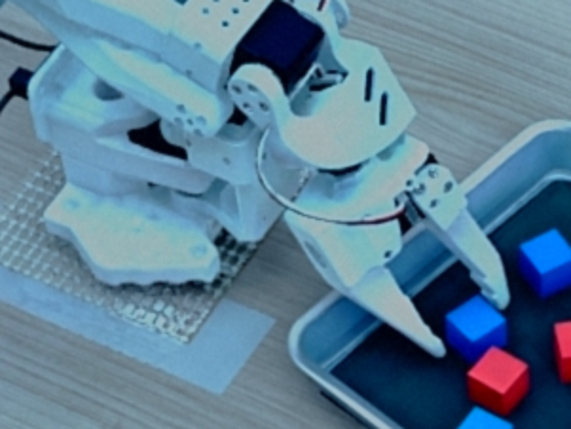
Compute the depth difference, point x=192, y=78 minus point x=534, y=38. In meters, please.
-0.21

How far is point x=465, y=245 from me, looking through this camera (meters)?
1.22

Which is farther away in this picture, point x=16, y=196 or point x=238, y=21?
point x=16, y=196

